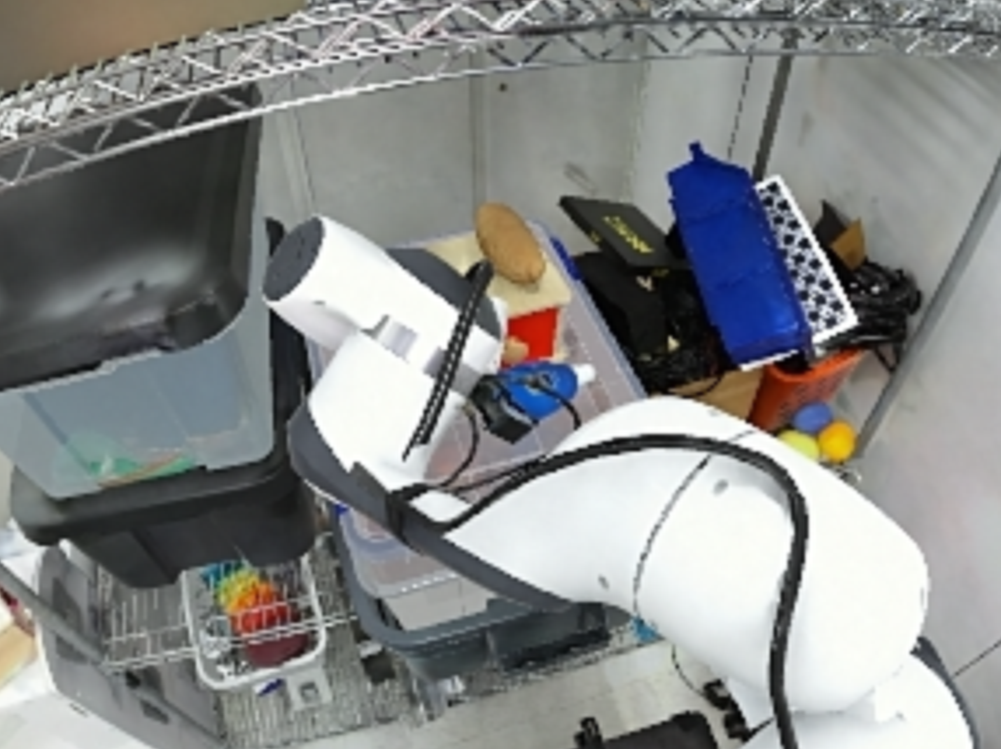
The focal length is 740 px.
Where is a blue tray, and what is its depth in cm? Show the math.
Location: (719, 257)
Edge pixels: (693, 273), (776, 242)
Apparent size = √((776 - 693)² + (273 - 242)²) = 89 px
Actual size ≈ 13.2 cm
Depth = focal length × actual size / apparent size = 740 × 13.2 / 89 = 109.8 cm
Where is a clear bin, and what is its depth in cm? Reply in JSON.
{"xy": [57, 442], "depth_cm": 72.3}
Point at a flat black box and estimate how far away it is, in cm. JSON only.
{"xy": [624, 232], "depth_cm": 122.0}
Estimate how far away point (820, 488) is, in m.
0.299
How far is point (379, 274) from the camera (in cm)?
48.1
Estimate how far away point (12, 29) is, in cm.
35.2
